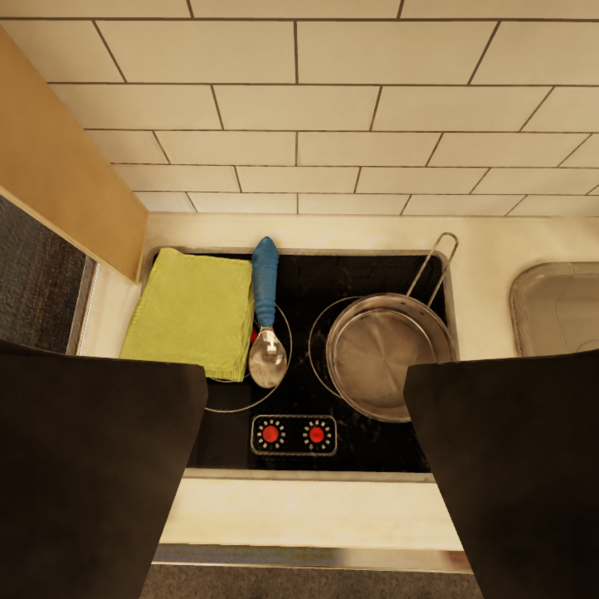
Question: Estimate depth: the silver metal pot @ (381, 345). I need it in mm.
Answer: ~305 millimetres

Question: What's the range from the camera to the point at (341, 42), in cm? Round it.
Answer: ~18 centimetres

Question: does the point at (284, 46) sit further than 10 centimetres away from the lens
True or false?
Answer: true

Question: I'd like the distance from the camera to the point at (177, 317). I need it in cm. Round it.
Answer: ~31 centimetres

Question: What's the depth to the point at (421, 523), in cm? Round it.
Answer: ~27 centimetres

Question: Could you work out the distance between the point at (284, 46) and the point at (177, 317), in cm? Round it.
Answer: ~21 centimetres

